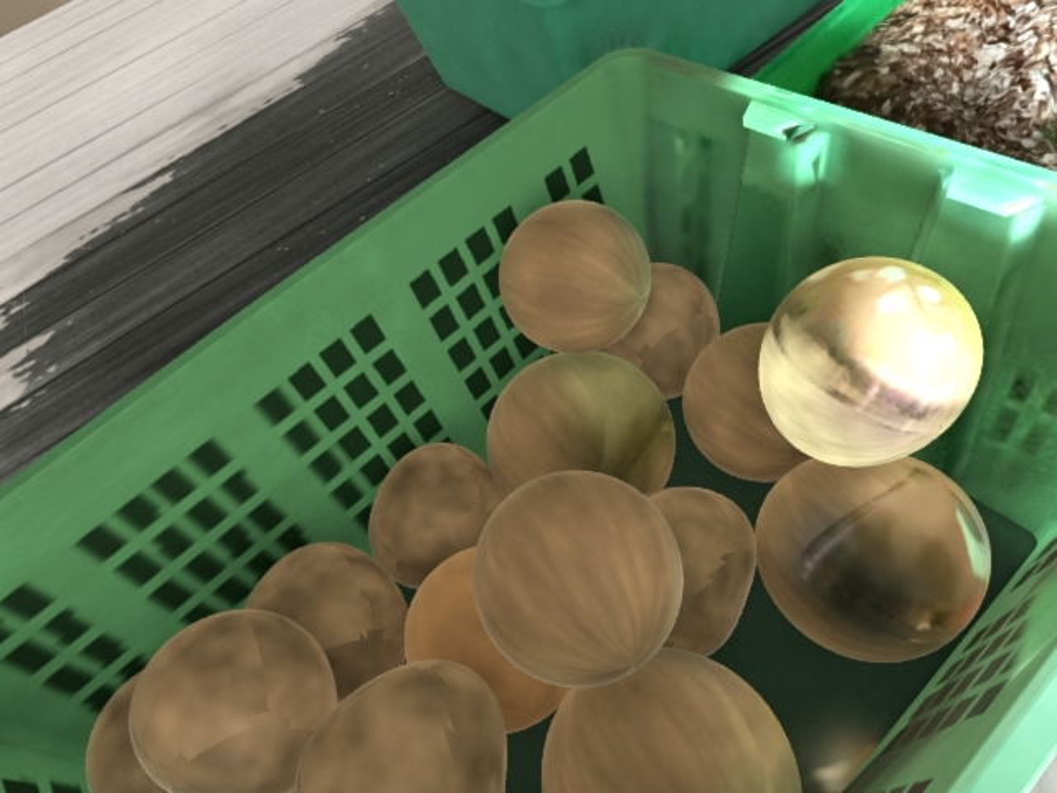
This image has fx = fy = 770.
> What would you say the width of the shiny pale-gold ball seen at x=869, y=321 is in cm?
10.9 cm
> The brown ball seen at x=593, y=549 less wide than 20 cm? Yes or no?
Yes
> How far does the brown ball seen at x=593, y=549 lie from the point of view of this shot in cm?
33.4 cm
